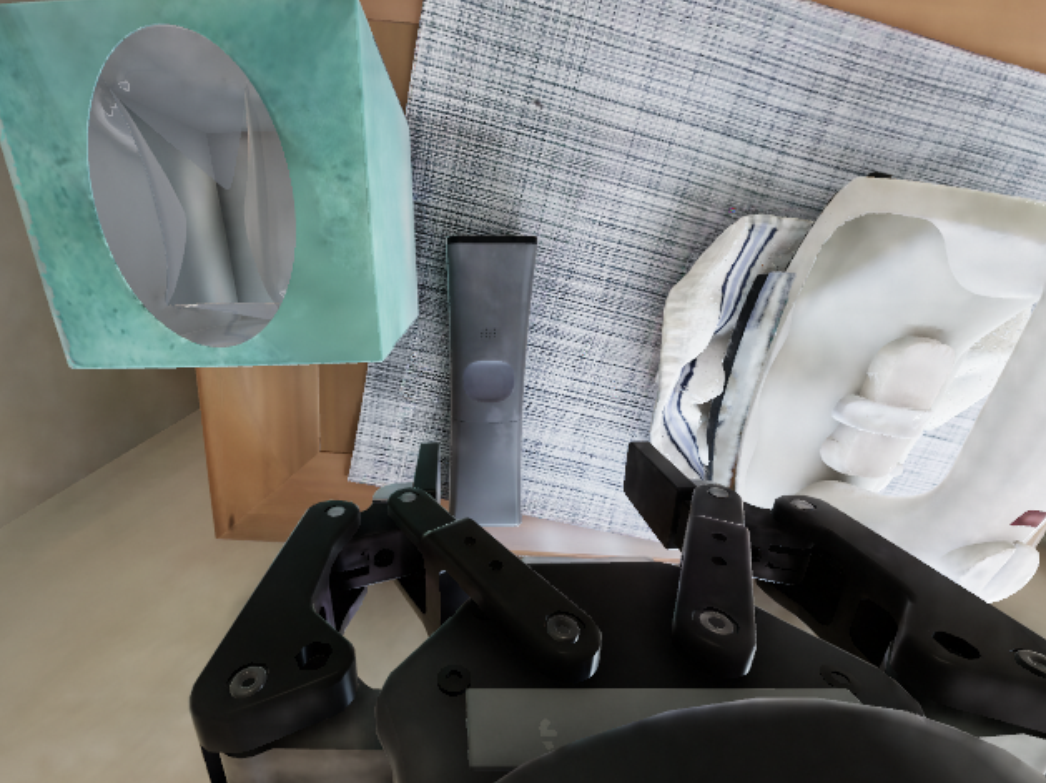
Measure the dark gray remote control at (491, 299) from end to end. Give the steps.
True size ≈ 11.0 cm
Edges: (491, 234), (491, 421)
Size in the image = 421 - 234 = 187 px
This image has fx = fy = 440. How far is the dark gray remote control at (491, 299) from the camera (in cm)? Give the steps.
Distance from the camera = focal length · true size / size in the image = 440 · 11.0 / 187 = 25.9 cm
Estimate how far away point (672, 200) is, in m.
0.261
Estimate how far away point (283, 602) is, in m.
0.083
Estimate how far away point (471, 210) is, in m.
0.263
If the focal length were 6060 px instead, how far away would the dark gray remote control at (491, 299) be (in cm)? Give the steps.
Distance from the camera = focal length · true size / size in the image = 6060 · 11.0 / 187 = 356.5 cm
